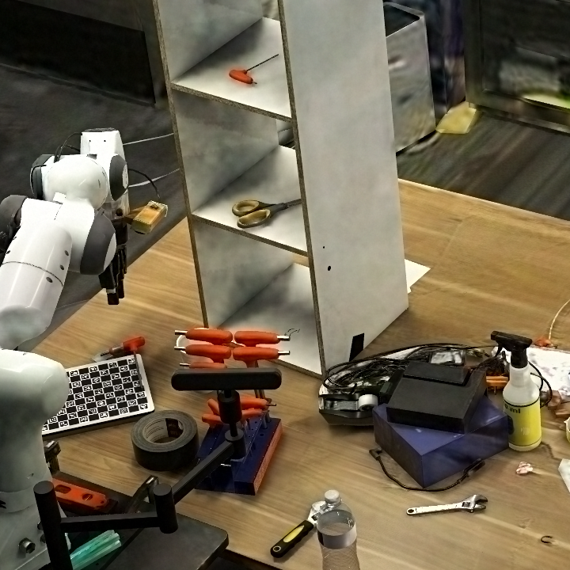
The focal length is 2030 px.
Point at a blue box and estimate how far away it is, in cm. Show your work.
Position in the image: (438, 451)
Edge pixels: (381, 447), (508, 436)
Size in pixels = sqrt((508 - 381)**2 + (447 - 436)**2) = 127 px
Real size ~ 24.3 cm
Depth = focal length * real size / size in pixels = 2030 * 24.3 / 127 = 388.4 cm
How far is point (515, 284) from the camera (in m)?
4.30
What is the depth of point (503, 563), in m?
3.61
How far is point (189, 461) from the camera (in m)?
3.90
